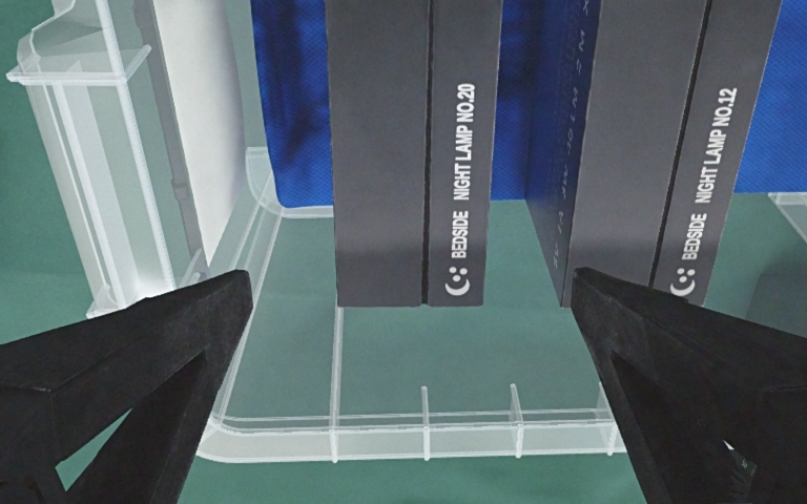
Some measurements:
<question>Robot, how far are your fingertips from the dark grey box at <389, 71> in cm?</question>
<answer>8.1 centimetres</answer>
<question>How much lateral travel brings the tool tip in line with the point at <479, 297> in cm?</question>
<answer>2.6 centimetres right</answer>
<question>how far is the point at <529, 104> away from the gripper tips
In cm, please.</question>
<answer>17.4 centimetres</answer>
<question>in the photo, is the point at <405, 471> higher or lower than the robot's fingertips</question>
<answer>Lower</answer>
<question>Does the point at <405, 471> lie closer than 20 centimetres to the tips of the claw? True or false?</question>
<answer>False</answer>
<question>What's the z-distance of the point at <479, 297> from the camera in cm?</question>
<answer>25.7 centimetres</answer>
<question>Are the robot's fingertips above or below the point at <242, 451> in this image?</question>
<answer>Above</answer>
